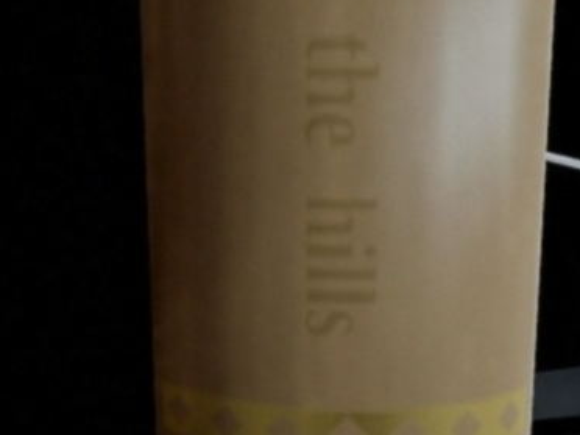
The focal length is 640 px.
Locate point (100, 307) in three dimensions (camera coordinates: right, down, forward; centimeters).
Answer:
(-4.1, 2.0, 13.9)

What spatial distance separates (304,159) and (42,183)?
0.076 m

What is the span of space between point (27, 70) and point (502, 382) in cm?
9.6

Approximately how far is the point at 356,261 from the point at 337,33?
0.069 ft

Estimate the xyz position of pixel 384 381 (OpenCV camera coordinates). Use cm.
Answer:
(0.9, 1.6, 6.2)

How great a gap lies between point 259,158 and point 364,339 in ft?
0.067

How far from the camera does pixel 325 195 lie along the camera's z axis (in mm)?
61

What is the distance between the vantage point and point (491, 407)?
6.6cm

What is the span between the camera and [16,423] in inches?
4.56

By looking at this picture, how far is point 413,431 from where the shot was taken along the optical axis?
6.3 centimetres

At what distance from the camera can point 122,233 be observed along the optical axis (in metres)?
0.147

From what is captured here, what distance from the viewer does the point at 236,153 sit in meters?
0.063

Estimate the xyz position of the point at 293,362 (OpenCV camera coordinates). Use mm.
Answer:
(0, 15, 63)

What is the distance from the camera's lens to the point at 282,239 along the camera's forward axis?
0.204 ft

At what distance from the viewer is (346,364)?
0.062 metres

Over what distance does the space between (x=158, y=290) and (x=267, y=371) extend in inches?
0.63

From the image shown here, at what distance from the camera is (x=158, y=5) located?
0.067 meters
